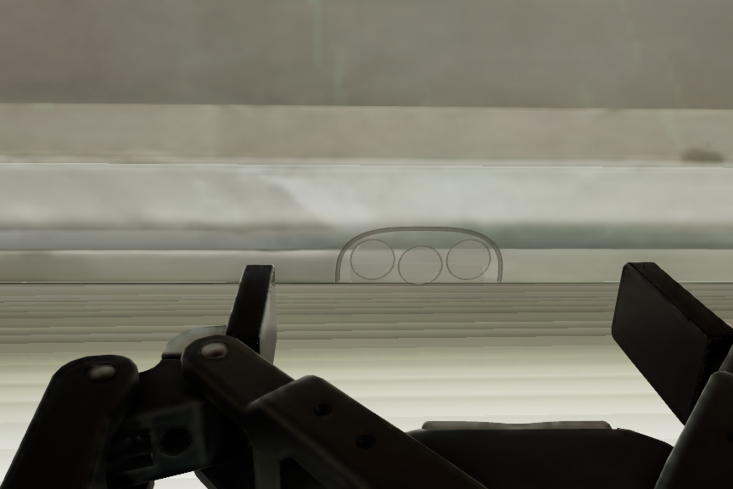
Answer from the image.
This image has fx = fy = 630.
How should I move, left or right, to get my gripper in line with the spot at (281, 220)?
Left
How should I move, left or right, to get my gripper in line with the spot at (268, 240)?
Left
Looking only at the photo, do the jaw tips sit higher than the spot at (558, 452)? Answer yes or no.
Yes
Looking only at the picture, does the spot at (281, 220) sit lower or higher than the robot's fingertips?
Higher
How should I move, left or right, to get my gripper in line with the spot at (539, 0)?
Right
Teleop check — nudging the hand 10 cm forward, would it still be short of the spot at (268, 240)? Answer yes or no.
No
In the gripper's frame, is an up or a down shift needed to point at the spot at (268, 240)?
Down
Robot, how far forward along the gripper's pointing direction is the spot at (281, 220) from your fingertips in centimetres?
5.5 cm
